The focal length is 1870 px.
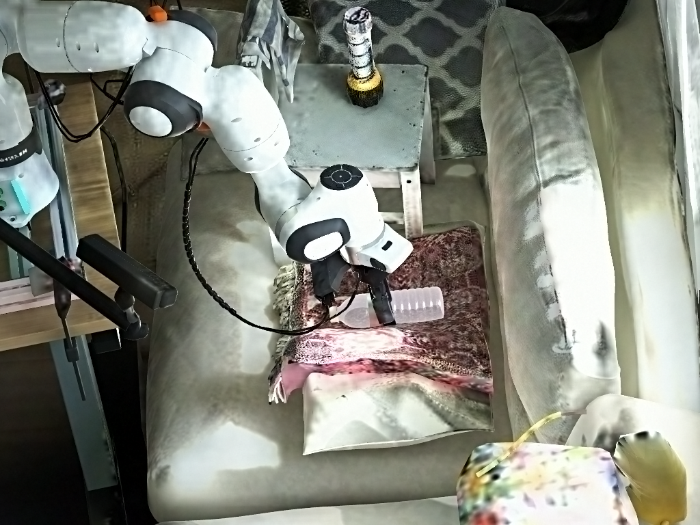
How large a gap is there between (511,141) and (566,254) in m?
0.359

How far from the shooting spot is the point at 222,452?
10.619 ft

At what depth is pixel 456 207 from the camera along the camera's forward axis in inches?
143.74

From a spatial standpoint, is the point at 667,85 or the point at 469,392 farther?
the point at 667,85

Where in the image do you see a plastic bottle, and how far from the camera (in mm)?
(406, 305), 3297 mm

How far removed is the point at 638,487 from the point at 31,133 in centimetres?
115.6

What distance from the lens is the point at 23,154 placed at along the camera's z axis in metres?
3.077

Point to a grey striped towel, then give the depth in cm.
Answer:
(288, 52), 336.8 cm

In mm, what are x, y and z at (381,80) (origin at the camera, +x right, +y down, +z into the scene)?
(57, -333, 3422)

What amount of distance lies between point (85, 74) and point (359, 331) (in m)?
1.758

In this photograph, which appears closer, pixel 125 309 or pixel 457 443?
pixel 125 309

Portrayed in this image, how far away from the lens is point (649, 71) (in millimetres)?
3448

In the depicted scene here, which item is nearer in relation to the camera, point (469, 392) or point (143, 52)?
point (143, 52)

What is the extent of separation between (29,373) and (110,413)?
32.5 centimetres

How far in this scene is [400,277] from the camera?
339.4 cm

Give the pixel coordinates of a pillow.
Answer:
(381, 396)

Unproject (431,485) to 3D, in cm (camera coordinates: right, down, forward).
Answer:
(14.1, 38.6, 323.4)

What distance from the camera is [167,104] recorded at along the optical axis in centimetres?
280.8

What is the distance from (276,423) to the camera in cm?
327.8

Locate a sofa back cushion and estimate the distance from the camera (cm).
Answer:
[575, 329], 289.7 cm

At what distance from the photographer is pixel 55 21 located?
283.7 cm
